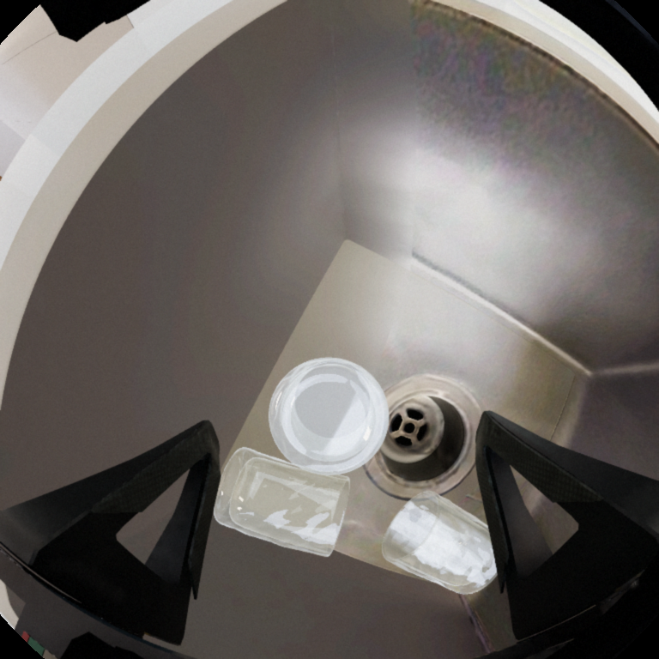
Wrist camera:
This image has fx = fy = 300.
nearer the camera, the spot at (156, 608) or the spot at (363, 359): spot at (156, 608)
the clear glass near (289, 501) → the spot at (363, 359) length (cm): 12.8
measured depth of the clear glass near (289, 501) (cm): 17.6
